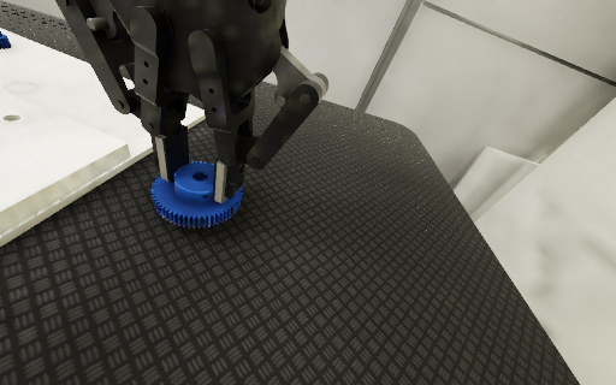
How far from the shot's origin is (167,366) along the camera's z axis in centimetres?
12.1

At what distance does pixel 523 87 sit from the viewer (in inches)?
43.14

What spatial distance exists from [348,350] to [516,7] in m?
1.31

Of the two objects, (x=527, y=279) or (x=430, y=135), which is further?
(x=430, y=135)

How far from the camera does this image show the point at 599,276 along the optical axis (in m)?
0.71

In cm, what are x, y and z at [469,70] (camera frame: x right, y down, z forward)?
(71.2, -53.7, 106.4)

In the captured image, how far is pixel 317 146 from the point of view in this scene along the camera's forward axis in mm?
318

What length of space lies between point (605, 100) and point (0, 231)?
1.87 meters

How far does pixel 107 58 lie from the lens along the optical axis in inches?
4.94

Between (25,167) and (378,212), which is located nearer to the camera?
(25,167)

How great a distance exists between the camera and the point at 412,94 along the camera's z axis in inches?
45.86

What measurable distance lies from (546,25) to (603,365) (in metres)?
1.17

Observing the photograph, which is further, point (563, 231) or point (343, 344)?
point (563, 231)

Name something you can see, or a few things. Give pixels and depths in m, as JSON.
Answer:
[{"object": "large blue gear", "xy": [187, 191], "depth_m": 0.163}]

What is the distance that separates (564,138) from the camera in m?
1.26

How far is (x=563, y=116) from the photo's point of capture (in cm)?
117.6

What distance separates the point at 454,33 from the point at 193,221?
1234 millimetres

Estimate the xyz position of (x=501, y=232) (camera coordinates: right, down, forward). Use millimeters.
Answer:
(811, 169, 1016)
